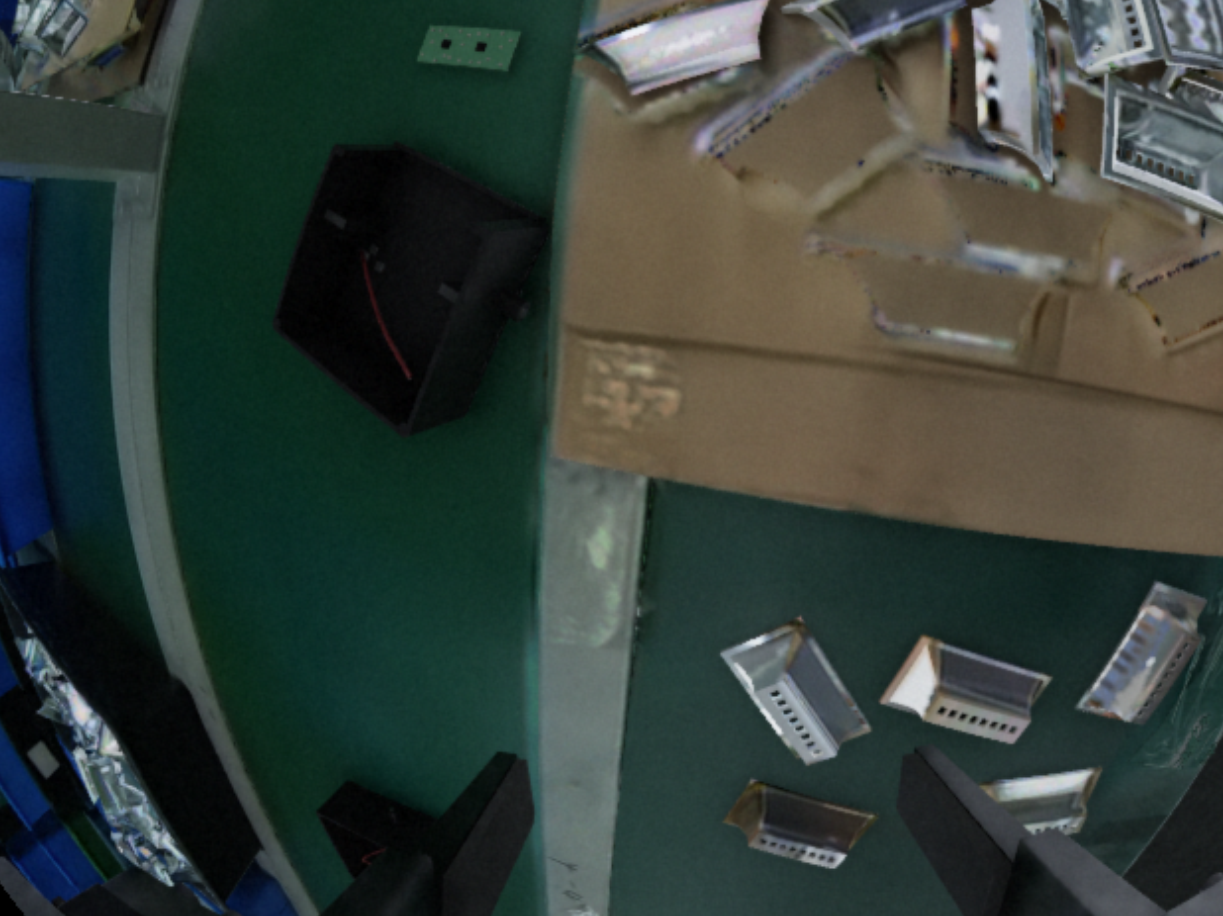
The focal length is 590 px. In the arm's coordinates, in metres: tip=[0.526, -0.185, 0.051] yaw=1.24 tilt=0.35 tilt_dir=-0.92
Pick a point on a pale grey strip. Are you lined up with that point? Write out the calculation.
Pale grey strip: at (588, 772)
Where the gripper would land: (766, 569)
Offset right in the picture ≈ -0.076 m
Offset up in the picture ≈ -0.120 m
Picture right, in the arm's axes = (cos(yaw), sin(yaw)) = (cos(1.24), sin(1.24)) = (0.325, 0.946)
Picture up, in the arm's axes = (-sin(yaw), cos(yaw)) = (-0.946, 0.325)
Move = offset right × picture right + offset up × picture up = -0.076 × (0.325, 0.946) + (-0.120) × (-0.946, 0.325) = (0.089, -0.111) m
New position = tip + move = (0.526, -0.185) + (0.089, -0.111) = (0.615, -0.296) m
Distance to move = √(0.089² + (-0.111)²) = 0.142 m
Lined up (within 0.02 m)? 0.142 ≥ 0.02, so no
